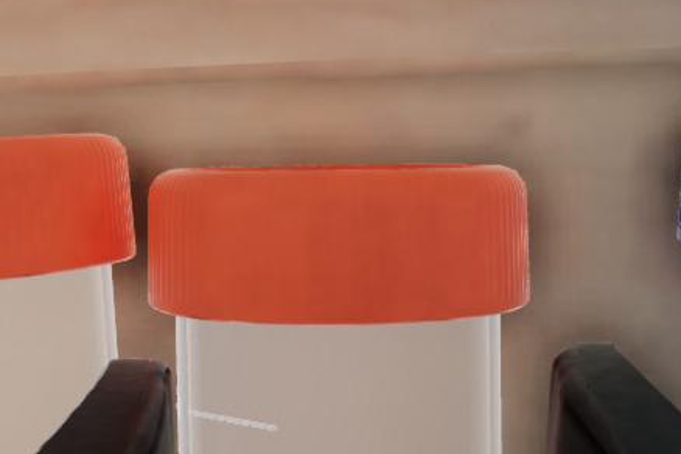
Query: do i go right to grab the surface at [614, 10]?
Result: yes
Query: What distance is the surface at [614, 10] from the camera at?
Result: 0.135 meters
